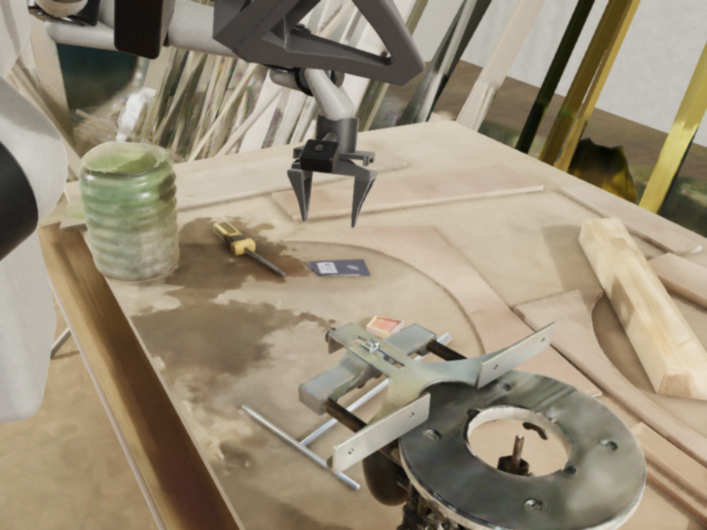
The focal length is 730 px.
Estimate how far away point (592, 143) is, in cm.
226.7
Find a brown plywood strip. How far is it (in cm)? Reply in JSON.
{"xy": [448, 180], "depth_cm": 151.9}
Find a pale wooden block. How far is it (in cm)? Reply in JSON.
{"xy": [621, 275], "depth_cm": 110.0}
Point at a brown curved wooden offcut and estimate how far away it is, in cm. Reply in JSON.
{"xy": [395, 241], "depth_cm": 128.9}
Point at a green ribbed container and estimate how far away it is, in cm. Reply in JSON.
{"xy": [141, 185], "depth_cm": 109.5}
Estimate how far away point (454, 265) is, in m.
1.213
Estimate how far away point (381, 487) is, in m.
0.604
